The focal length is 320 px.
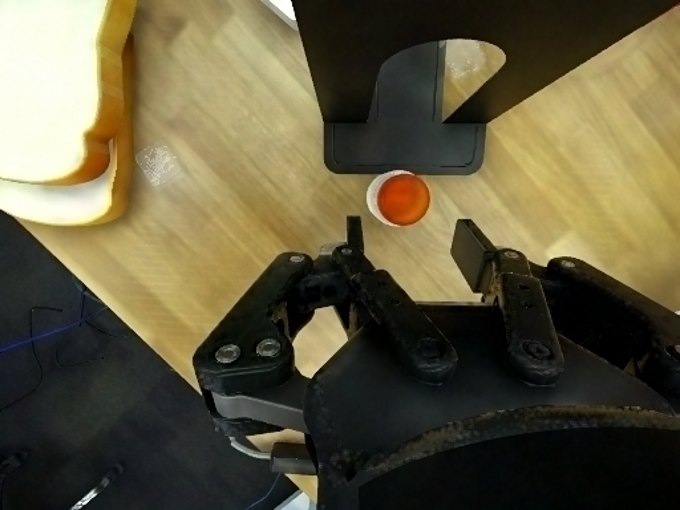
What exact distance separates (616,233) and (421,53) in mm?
197

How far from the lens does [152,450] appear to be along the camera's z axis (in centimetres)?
110.3

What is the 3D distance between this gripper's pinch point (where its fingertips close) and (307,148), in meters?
0.11

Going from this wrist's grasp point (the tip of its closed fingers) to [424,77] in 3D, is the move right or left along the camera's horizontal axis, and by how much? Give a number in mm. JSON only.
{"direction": "right", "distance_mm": 24}

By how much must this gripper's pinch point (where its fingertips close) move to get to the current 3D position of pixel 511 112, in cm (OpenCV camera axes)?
(8.8, -9.0, 5.6)

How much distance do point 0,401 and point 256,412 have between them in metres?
1.59

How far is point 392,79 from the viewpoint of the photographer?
0.22 meters

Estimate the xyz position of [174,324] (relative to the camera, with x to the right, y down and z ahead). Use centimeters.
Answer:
(-13.6, 5.7, 26.0)

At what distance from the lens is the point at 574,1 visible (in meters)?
0.10

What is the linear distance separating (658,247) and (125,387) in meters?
1.34

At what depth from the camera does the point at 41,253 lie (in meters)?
0.99

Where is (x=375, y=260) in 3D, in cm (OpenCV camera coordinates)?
(2.8, 0.5, 24.7)

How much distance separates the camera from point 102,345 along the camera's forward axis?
1.04 meters

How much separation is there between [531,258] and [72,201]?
34.1 centimetres

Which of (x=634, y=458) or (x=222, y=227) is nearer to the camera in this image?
(x=634, y=458)

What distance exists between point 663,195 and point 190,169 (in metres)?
0.35

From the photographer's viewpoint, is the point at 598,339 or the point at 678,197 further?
the point at 678,197

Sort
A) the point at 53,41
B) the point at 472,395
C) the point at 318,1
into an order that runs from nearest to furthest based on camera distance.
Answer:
1. the point at 472,395
2. the point at 318,1
3. the point at 53,41

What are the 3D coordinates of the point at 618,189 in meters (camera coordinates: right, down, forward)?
(0.206, -0.049, 0.234)

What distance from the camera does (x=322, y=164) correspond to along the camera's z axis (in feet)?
0.77

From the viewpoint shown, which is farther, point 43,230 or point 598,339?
point 43,230

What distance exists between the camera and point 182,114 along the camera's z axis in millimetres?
232

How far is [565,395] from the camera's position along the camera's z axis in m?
0.07

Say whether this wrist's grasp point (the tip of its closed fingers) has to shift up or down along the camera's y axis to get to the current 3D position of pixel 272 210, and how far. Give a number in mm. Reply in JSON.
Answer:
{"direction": "up", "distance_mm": 22}

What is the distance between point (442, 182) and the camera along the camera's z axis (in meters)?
0.24

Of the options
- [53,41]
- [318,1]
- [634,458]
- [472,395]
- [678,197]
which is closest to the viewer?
[634,458]

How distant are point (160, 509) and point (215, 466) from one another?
11.05 inches
